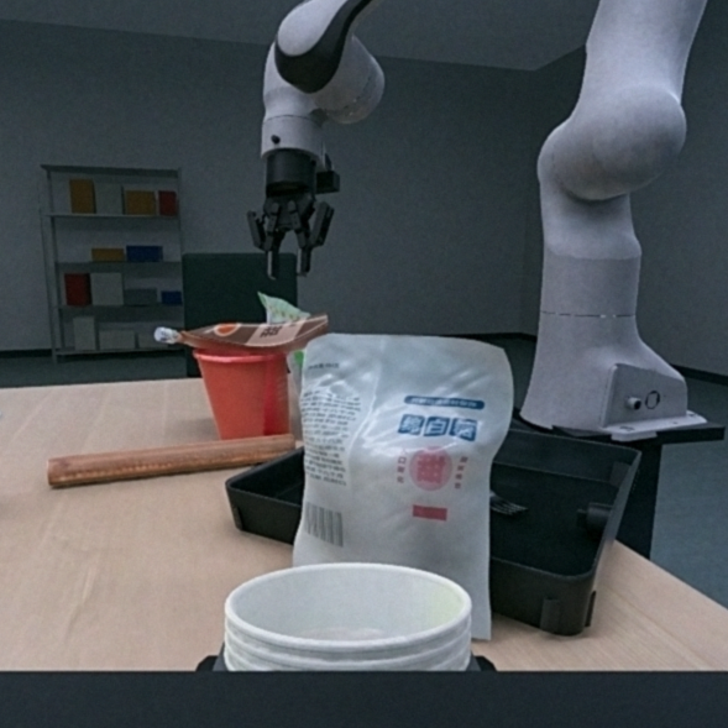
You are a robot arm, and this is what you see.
**Question:** How big is the sideways gap from the hand to the brown wooden rolling pin at pixel 148,462, and which way (centimeters)?
**Answer:** Left by 18.6 centimetres.

**Question:** Given the gripper's current pointing direction, how far ahead of the fingertips is the brown wooden rolling pin at pixel 148,462 (centimeters)?
**Answer:** 37.2 centimetres.

